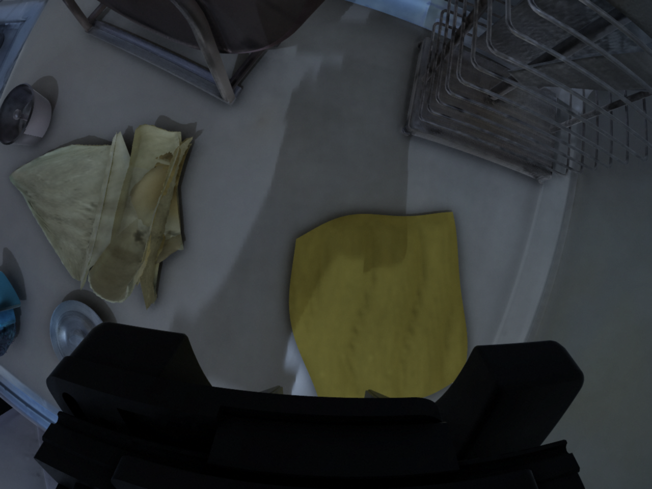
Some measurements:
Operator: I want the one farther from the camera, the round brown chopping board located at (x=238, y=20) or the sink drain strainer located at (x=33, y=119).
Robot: The sink drain strainer
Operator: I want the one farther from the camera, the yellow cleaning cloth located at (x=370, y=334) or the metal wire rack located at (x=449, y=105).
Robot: The yellow cleaning cloth
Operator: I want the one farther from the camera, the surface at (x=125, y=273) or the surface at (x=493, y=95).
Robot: The surface at (x=125, y=273)
